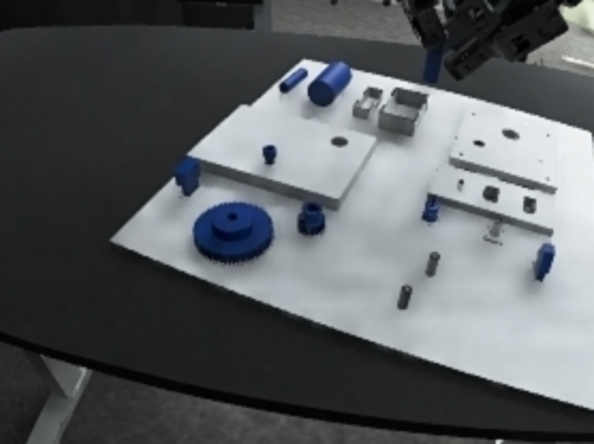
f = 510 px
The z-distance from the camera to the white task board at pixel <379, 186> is 44.9 centimeters.
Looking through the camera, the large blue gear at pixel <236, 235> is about 37.7 centimeters away.
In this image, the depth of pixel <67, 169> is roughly 47.5 centimeters.
